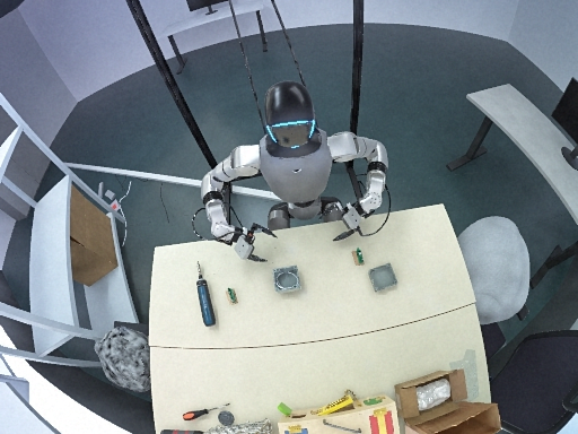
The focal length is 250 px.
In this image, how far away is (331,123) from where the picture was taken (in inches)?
88.34

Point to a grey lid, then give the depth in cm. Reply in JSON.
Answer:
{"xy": [377, 278], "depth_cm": 77.4}

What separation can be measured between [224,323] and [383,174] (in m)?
0.701

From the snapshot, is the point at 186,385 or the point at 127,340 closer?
the point at 186,385

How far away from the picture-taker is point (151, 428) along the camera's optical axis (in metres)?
0.836

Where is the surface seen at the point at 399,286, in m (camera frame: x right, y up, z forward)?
(0.358, -0.226, 0.753)

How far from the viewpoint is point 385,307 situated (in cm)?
72.7

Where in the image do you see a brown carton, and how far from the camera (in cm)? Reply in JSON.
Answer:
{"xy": [86, 220], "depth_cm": 140.6}

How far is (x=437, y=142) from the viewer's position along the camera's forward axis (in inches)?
78.69

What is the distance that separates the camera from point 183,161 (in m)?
2.266

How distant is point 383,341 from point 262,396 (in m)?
0.406

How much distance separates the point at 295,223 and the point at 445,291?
47.06 inches

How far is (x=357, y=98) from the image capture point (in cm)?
127.9

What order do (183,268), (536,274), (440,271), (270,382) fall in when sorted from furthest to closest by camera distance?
1. (536,274)
2. (183,268)
3. (440,271)
4. (270,382)

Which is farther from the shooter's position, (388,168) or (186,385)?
(388,168)

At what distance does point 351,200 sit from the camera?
182.2 centimetres

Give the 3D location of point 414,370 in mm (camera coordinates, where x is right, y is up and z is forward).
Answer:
(386, -469, 615)

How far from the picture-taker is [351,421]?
0.477m

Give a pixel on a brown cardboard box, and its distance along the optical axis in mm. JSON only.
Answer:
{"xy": [408, 397], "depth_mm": 524}

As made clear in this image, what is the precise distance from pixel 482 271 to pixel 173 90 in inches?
63.04
